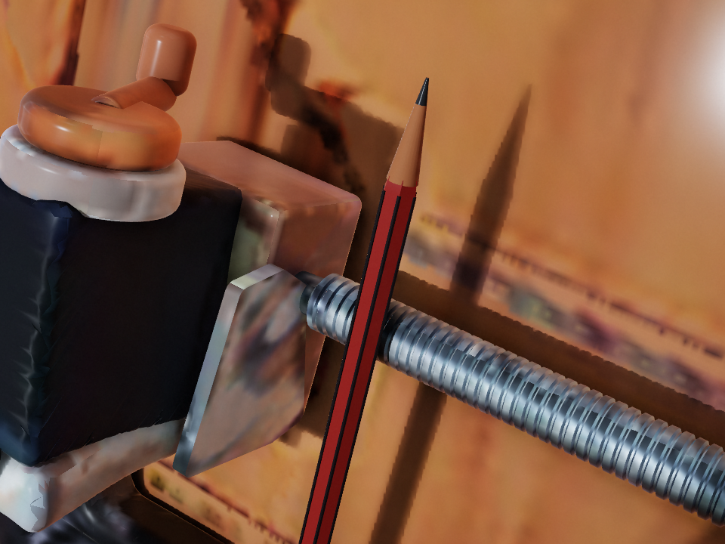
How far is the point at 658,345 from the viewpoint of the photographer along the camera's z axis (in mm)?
223

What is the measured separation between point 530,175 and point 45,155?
98mm

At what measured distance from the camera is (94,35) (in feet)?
0.961

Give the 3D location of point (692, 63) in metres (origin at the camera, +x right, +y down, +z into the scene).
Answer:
(0.062, -0.039, 0.213)

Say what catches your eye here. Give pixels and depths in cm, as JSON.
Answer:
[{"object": "red pencil", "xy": [340, 423], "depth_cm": 22.8}]

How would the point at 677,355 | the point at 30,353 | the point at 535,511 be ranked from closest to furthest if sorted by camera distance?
the point at 30,353
the point at 677,355
the point at 535,511

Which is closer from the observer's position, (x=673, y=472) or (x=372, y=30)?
(x=673, y=472)

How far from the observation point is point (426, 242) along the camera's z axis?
248 millimetres

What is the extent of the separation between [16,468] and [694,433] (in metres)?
0.128

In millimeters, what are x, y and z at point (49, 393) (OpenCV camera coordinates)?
(-55, 21, 197)

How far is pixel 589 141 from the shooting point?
0.740 feet

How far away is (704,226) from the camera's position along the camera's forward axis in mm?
215

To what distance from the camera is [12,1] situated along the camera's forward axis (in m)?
0.308

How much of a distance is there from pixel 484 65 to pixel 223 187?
0.196 feet

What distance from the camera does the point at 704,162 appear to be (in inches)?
8.42

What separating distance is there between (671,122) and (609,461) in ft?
0.214

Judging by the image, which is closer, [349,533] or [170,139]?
[170,139]

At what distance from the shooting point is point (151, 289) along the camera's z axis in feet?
0.713
